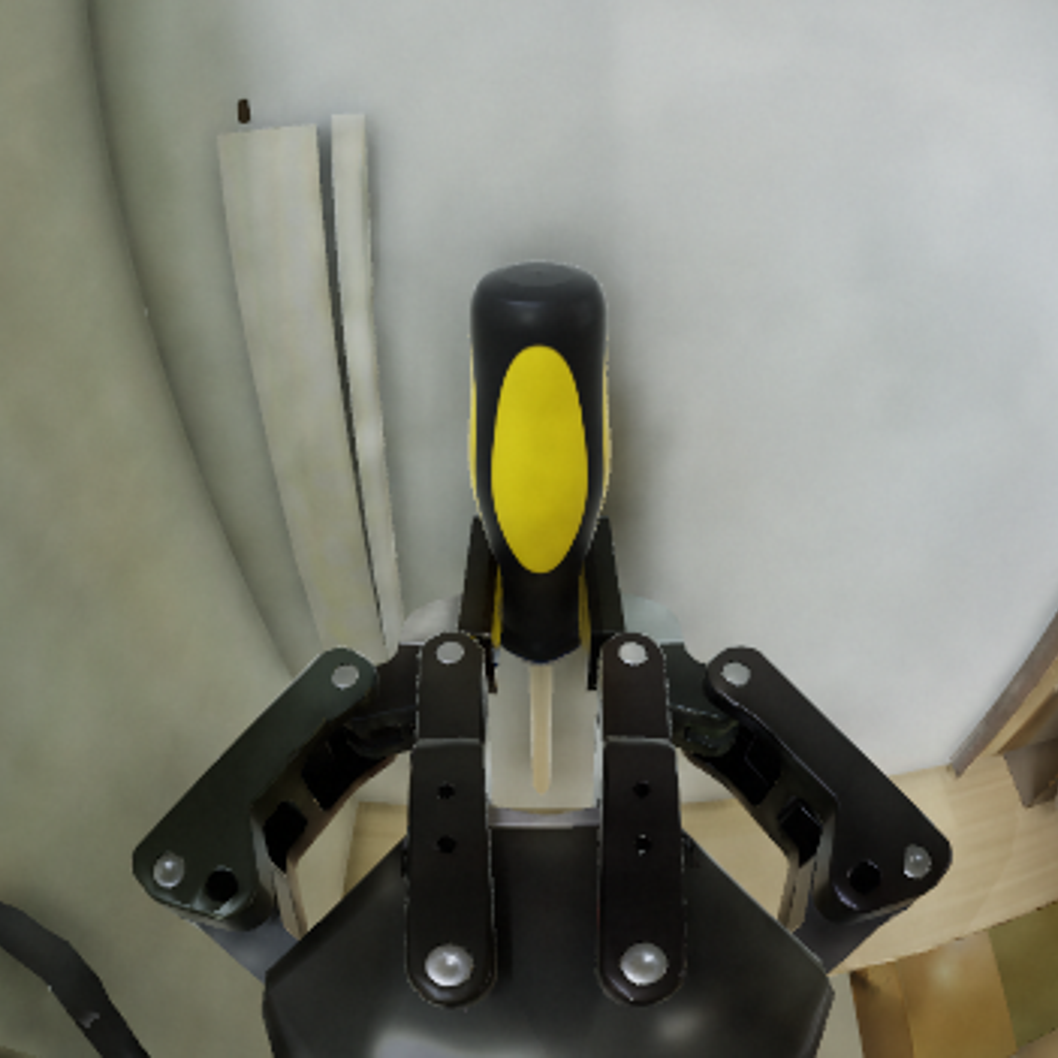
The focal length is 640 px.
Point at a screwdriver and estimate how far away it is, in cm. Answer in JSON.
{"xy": [532, 366], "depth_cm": 10.0}
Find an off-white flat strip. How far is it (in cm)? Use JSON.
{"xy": [308, 357], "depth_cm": 13.1}
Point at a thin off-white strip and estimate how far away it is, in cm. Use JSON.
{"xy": [354, 158], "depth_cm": 10.6}
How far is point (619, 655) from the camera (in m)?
0.113
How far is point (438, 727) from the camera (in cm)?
10.0
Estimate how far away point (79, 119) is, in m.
0.093
